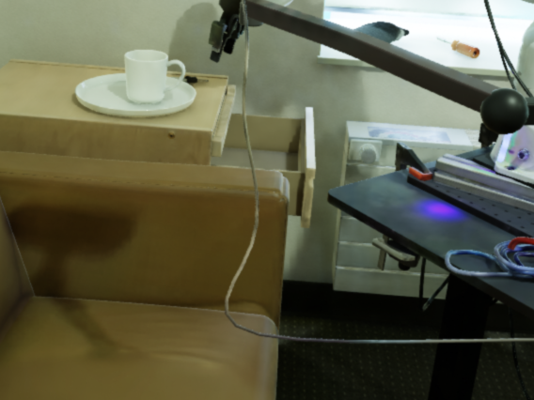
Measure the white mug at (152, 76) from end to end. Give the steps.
True size ≈ 12.3 cm
Endpoints: (125, 76), (184, 76)
Size in the image = 184 - 125 = 59 px
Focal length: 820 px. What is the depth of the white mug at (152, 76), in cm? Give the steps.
Depth = focal length × true size / size in the image = 820 × 12.3 / 59 = 170.9 cm
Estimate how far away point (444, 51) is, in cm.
219.9
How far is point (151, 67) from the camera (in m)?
1.717
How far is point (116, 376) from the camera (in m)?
1.329
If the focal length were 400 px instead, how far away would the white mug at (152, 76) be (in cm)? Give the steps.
Depth = focal length × true size / size in the image = 400 × 12.3 / 59 = 83.4 cm
